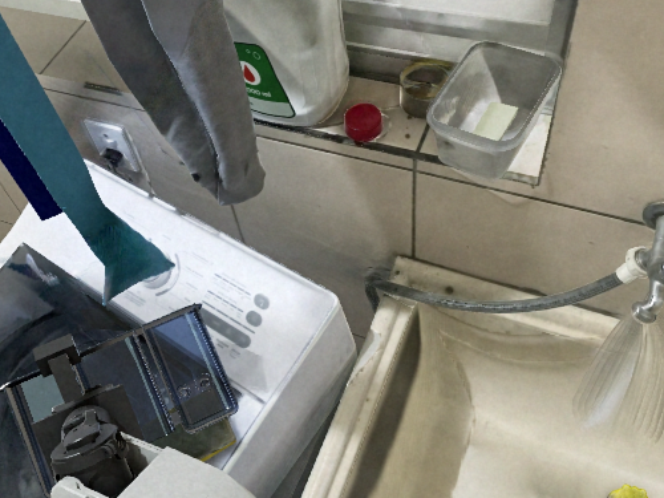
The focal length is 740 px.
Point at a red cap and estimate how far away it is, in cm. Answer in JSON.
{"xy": [361, 116], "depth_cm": 97.7}
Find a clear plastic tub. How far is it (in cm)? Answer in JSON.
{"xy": [474, 154], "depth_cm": 86.5}
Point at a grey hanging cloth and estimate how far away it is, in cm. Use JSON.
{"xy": [201, 96], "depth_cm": 76.2}
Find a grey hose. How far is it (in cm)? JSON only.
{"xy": [545, 306], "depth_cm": 95.2}
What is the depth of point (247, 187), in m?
0.925
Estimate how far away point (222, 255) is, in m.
1.086
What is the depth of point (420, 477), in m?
1.221
